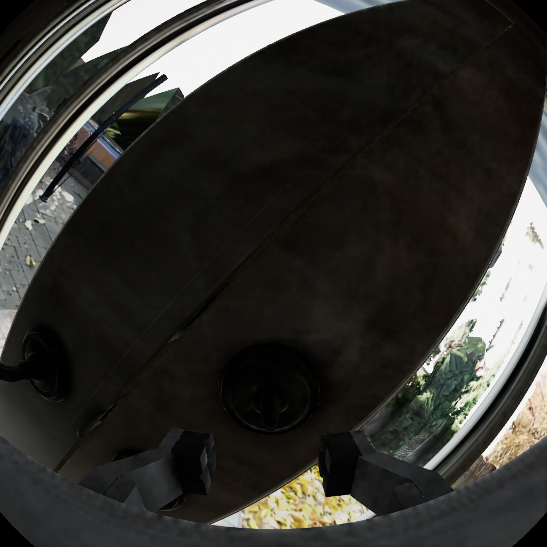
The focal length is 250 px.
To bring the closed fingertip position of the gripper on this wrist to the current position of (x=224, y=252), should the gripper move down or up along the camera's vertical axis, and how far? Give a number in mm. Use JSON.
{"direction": "up", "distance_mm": 75}

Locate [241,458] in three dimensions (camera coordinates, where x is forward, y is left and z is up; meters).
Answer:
(0.139, 0.022, -0.127)

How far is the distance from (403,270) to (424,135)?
0.363ft

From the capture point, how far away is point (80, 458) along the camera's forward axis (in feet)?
0.450

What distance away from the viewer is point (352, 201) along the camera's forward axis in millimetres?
146

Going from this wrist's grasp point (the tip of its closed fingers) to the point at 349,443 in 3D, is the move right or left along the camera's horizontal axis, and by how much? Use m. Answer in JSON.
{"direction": "right", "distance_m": 0.026}

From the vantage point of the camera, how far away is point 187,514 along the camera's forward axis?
0.443 feet

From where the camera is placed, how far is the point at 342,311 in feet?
0.470

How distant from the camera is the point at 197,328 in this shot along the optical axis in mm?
143

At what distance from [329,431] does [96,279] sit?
191 millimetres

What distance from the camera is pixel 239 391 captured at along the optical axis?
0.128m

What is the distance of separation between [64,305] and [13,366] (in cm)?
7.0

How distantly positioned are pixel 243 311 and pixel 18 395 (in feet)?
0.893

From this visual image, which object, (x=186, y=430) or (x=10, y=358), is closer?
(x=186, y=430)

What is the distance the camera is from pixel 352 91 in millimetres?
153

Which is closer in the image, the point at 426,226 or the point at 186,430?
the point at 186,430

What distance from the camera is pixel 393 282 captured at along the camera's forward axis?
14.4 cm

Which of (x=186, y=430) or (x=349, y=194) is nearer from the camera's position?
(x=186, y=430)

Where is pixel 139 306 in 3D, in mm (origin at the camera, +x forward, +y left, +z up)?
(145, 87, -21)

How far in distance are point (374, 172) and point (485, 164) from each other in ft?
0.401

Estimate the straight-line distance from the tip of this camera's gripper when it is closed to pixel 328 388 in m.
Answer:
0.076

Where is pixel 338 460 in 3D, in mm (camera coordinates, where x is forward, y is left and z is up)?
(56, -19, -54)

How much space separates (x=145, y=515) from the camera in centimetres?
2.5

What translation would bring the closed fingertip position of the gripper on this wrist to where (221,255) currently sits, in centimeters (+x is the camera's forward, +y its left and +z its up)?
(7.2, 2.9, 7.4)

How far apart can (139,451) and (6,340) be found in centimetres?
19.0
